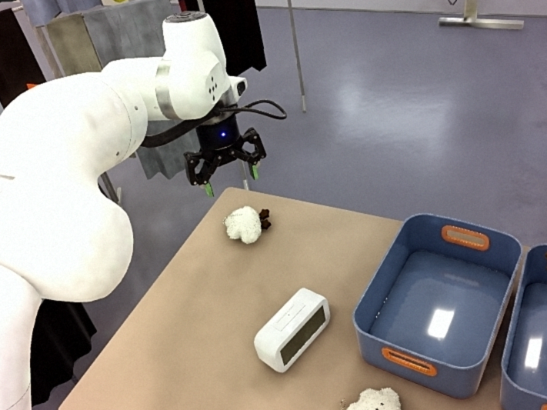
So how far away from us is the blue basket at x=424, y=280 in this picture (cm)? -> 101.2 cm
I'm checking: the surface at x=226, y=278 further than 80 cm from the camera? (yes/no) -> yes
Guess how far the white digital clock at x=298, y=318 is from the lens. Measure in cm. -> 92.2 cm
